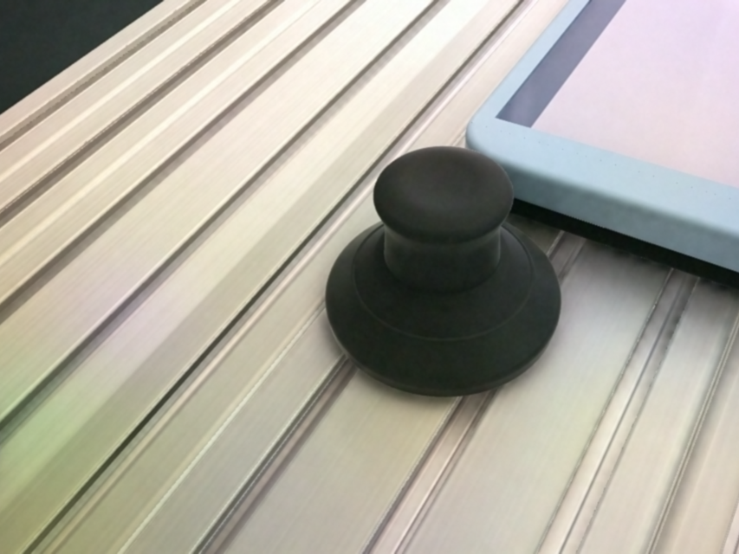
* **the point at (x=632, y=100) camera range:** 0.281 meters.
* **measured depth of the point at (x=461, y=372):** 0.230 meters.
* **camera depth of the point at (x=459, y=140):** 0.324 meters.
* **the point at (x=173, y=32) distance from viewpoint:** 0.396 meters.
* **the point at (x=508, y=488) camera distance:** 0.216 meters.
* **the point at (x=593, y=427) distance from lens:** 0.228 meters.
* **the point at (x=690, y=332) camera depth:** 0.248 meters.
